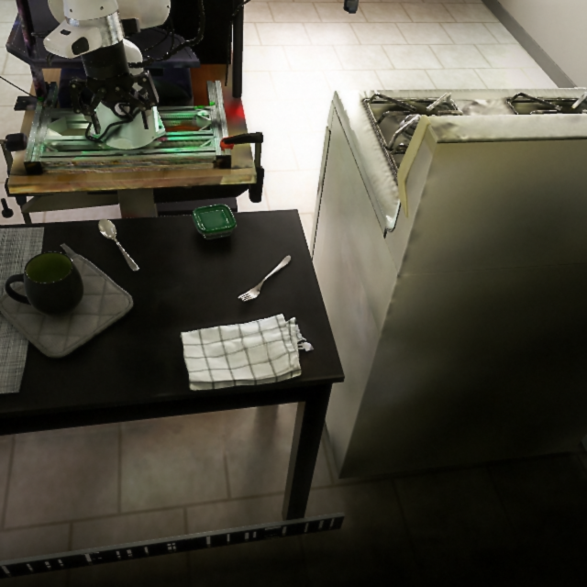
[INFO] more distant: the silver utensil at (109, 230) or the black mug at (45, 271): the silver utensil
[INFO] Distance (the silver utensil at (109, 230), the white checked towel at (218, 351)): 0.4 m
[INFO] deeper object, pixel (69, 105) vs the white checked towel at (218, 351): pixel (69, 105)
